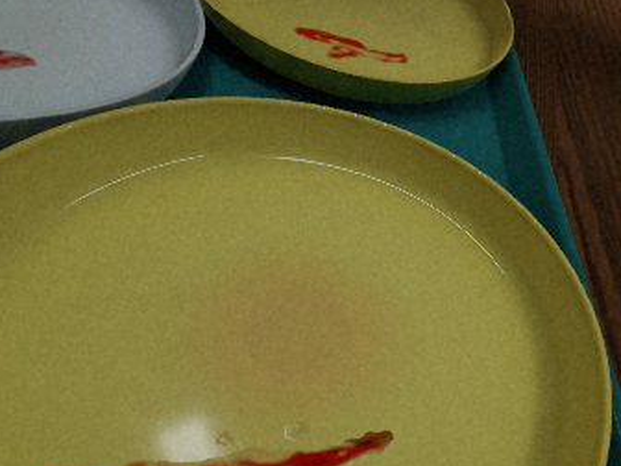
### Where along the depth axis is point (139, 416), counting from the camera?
13.0cm.

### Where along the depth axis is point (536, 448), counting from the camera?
12.1cm.

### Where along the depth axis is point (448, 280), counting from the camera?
16.6cm.

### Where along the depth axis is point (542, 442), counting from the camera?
12.2cm.

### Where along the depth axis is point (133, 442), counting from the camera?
12.5cm.

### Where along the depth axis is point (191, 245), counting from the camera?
17.0cm.

